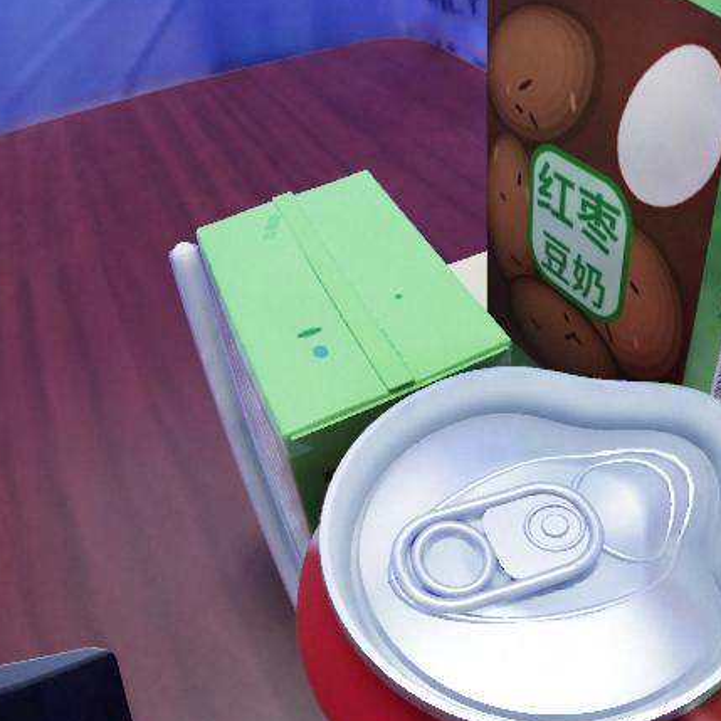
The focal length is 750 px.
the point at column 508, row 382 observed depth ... 10.3 centimetres.
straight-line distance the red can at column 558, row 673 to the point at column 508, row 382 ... 4.3 centimetres.
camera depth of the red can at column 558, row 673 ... 7.3 centimetres.
